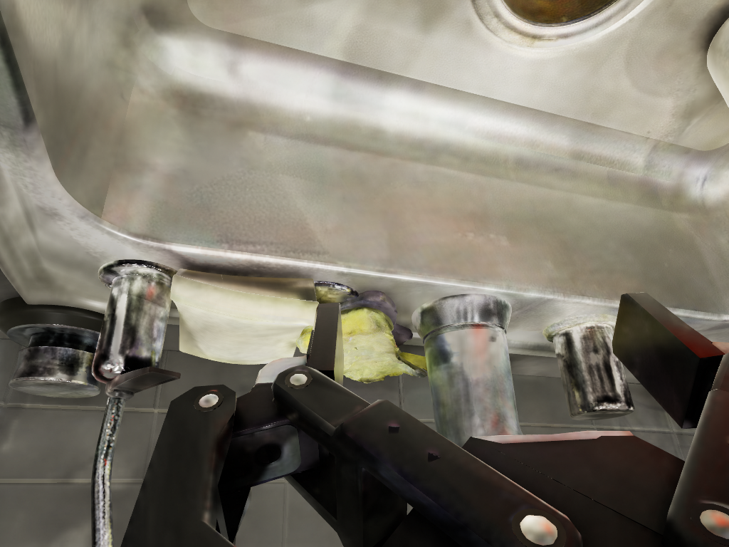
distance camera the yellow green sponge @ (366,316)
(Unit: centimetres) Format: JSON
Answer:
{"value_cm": 30.2}
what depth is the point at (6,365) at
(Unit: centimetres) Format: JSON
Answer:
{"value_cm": 35.2}
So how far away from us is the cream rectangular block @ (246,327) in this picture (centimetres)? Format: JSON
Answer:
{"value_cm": 27.1}
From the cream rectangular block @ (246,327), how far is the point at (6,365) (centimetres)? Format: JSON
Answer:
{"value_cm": 20.6}
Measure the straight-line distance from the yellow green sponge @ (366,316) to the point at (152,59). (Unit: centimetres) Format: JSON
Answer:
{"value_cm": 19.2}
